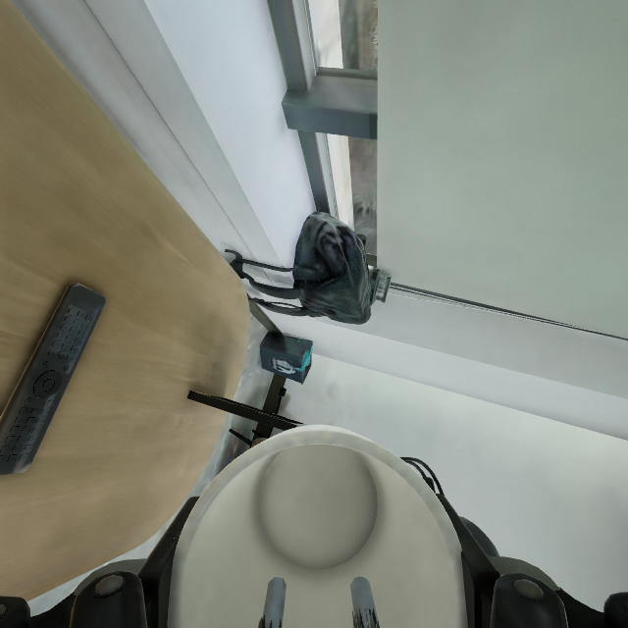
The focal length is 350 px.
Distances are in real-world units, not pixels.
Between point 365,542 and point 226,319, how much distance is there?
0.57m

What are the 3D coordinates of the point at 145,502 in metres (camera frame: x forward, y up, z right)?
(0.569, -0.305, -0.271)

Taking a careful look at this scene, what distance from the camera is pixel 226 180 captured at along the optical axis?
742 mm

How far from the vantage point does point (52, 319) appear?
0.33 meters

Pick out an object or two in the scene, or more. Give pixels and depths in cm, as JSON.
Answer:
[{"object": "dark blue box", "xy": [286, 353], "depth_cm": 209.7}, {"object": "black backpack", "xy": [339, 277], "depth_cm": 101.5}, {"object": "remote control", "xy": [60, 351], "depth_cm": 34.5}]

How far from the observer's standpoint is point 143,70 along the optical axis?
0.53 meters

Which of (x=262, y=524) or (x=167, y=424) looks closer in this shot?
(x=262, y=524)

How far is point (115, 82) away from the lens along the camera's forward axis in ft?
1.88

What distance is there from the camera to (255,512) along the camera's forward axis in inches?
6.40

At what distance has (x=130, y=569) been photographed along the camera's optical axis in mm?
83

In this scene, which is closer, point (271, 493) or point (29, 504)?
point (271, 493)

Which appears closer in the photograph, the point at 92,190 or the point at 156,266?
the point at 92,190

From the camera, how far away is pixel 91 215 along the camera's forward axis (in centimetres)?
35.4

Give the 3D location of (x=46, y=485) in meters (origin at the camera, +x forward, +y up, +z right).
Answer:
(0.379, -0.184, -0.287)

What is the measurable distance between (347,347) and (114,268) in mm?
1705

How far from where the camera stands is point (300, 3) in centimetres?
68.4

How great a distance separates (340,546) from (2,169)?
0.35 metres

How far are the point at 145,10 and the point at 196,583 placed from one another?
0.59 meters
